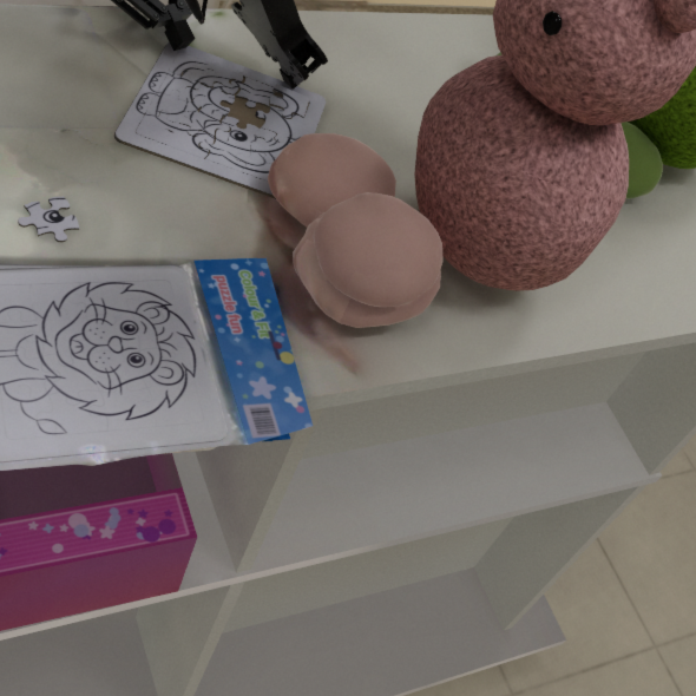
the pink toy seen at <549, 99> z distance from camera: 63.8 cm.
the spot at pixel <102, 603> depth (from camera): 99.6 cm.
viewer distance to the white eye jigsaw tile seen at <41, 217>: 70.4 cm.
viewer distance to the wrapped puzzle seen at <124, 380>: 62.7 cm.
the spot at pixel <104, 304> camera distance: 65.8 cm.
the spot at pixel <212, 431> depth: 62.2 cm.
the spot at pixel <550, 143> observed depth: 66.5 cm.
